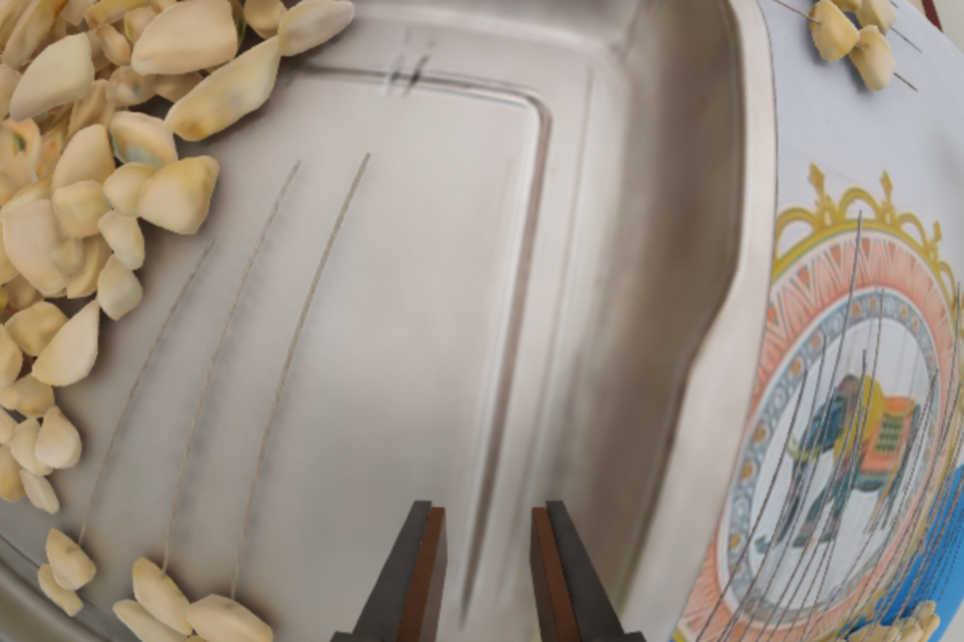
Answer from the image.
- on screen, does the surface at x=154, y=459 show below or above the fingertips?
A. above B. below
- A. above
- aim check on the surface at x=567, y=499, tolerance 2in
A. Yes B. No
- A. Yes
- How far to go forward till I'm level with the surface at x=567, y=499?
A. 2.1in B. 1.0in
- A. 2.1in
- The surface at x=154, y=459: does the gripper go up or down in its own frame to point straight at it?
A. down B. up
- A. down
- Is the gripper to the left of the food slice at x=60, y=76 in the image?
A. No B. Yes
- A. No
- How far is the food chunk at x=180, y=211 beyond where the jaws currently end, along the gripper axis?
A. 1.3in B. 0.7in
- A. 1.3in
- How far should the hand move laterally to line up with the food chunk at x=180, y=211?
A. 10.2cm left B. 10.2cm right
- A. 10.2cm left
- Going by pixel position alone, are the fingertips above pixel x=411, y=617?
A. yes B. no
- A. yes
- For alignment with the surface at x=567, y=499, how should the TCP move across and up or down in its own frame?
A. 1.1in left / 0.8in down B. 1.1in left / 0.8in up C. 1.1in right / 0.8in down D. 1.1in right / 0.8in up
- C. 1.1in right / 0.8in down
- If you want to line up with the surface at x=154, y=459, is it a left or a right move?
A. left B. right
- A. left
